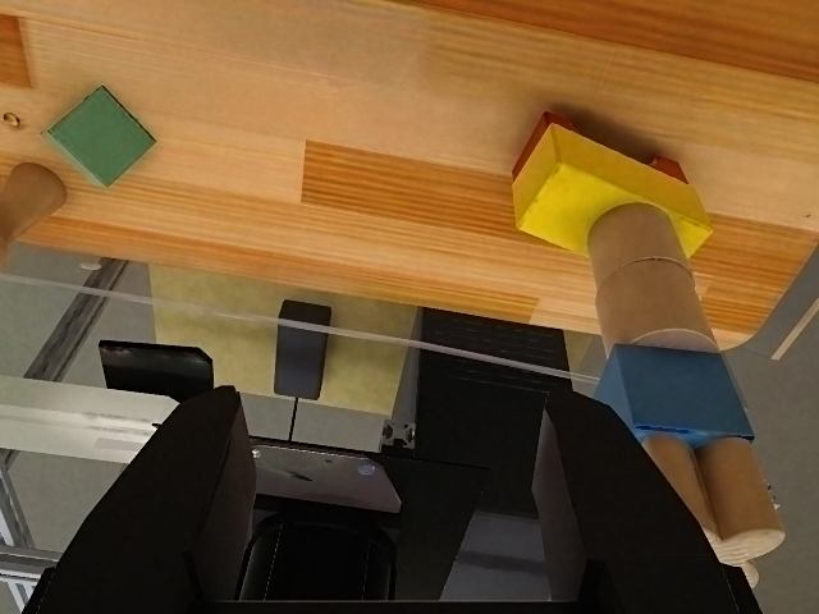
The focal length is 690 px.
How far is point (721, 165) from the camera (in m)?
0.277
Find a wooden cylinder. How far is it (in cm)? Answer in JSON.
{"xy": [653, 298], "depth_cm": 18.9}
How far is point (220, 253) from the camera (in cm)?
32.1
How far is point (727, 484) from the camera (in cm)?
15.4
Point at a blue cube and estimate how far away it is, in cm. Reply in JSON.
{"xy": [648, 385], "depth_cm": 17.1}
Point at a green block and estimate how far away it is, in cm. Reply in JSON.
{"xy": [111, 147], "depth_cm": 27.5}
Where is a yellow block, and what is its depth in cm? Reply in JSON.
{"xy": [549, 189], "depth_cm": 22.3}
